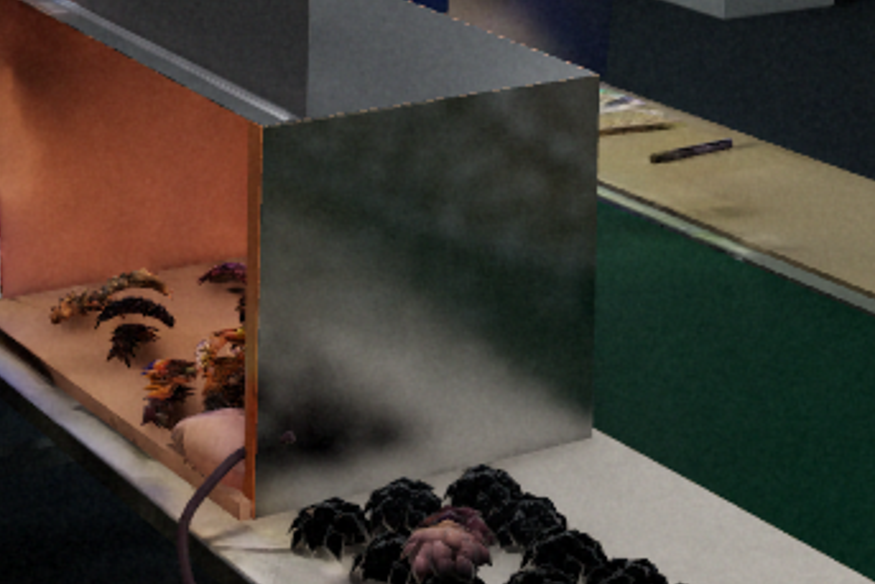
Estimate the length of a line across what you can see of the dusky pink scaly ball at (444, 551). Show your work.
Real size ≈ 6.1 cm
Edges: (400, 554), (489, 550)
Size in the image = sqrt((489 - 400)^2 + (554 - 550)^2) = 89 px
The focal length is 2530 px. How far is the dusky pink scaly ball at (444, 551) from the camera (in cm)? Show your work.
Depth = focal length * real size / size in the image = 2530 * 6.1 / 89 = 173.4 cm
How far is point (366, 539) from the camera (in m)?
1.817
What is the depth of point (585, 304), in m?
2.004
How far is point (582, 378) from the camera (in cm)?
202.3
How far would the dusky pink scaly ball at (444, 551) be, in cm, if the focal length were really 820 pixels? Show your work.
Depth = focal length * real size / size in the image = 820 * 6.1 / 89 = 56.2 cm
